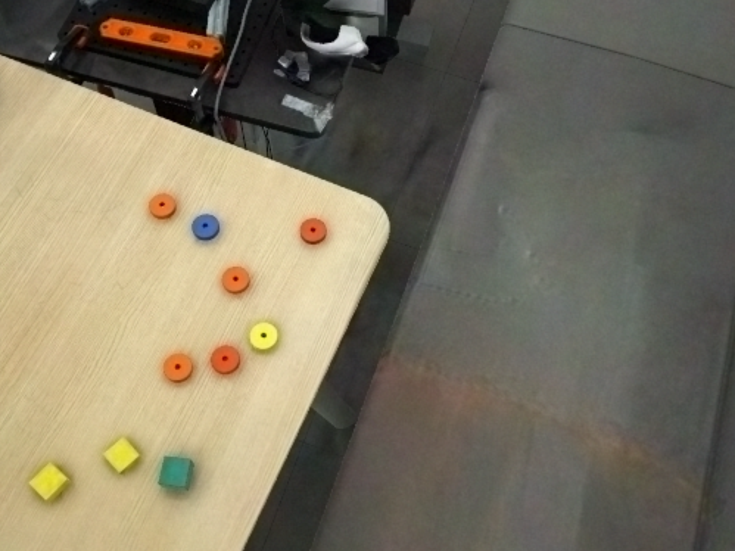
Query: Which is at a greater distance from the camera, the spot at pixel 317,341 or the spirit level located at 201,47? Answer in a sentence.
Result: Of the spot at pixel 317,341 and the spirit level located at 201,47, the one with the larger depth is the spirit level located at 201,47.
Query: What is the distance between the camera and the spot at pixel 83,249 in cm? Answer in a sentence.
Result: The distance between the lens and the spot at pixel 83,249 is 112.8 centimeters.
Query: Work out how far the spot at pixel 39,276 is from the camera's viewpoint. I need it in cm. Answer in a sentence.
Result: The spot at pixel 39,276 appears at a camera distance of 110.9 centimeters.
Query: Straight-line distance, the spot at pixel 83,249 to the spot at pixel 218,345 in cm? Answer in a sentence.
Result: The vector from the spot at pixel 83,249 to the spot at pixel 218,345 has a length of 23.6 centimeters.
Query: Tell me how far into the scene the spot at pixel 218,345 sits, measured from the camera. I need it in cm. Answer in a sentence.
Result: The spot at pixel 218,345 is at a depth of 107.7 centimeters.
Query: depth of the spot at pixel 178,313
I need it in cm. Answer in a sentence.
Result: Along the camera's viewing axis, the spot at pixel 178,313 is 109.4 centimeters out.
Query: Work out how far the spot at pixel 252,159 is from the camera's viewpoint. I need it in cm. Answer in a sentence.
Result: The spot at pixel 252,159 has a depth from the camera of 119.6 centimeters.
